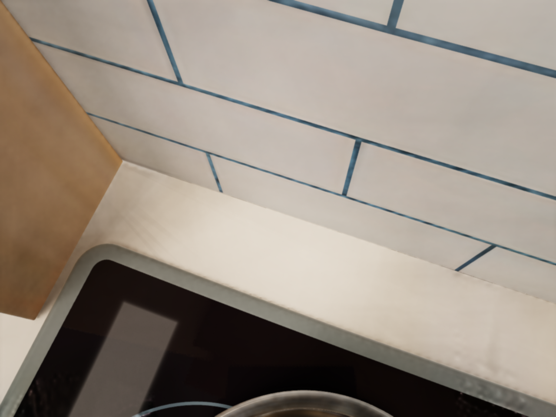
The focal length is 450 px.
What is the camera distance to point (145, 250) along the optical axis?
18.0 centimetres

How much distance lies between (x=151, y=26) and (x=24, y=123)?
0.06 m

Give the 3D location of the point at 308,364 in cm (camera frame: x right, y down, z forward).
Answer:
(1.1, 5.5, 15.9)

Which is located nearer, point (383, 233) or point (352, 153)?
point (352, 153)

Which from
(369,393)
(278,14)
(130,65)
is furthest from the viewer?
(369,393)

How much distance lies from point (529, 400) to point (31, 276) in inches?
7.05

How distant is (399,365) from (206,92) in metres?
0.11

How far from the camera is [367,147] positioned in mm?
115

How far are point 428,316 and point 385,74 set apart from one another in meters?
0.11

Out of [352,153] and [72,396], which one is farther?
[72,396]

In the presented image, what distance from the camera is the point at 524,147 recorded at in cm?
9.3

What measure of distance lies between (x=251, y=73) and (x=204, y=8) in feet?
0.06

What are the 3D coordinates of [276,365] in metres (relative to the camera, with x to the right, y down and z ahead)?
(-0.001, 0.056, 0.159)

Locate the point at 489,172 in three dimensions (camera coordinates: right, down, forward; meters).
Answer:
(0.050, -0.009, 0.106)

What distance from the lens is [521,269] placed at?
15.1 centimetres

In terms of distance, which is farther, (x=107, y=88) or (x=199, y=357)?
(x=199, y=357)

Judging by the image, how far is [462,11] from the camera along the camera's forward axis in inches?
2.72

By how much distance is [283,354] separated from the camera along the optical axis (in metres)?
0.16

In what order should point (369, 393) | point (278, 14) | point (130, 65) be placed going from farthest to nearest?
point (369, 393) > point (130, 65) > point (278, 14)

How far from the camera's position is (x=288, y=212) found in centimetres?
18.1

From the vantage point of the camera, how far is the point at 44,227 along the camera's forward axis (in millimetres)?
158

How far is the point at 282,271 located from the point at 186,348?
0.04 metres

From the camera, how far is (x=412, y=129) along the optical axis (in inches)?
3.98
